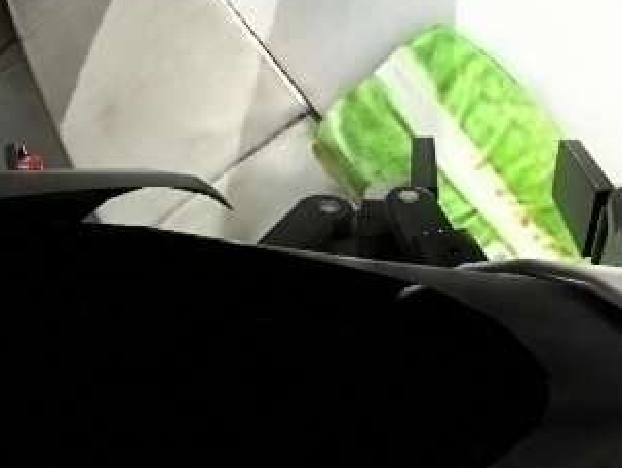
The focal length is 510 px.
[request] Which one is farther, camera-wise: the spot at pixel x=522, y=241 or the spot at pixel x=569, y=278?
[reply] spot at pixel x=522, y=241
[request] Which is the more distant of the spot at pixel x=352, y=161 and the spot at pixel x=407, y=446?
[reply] spot at pixel x=352, y=161
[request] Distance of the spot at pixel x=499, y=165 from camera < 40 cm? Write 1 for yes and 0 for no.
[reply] 1
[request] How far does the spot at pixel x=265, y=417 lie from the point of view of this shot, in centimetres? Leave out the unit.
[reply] 2.2
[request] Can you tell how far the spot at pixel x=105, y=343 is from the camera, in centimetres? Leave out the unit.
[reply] 2.2
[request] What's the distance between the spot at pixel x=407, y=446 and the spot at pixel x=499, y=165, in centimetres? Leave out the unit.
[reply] 17.2
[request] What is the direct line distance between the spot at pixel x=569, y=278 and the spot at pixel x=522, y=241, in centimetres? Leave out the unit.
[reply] 16.5
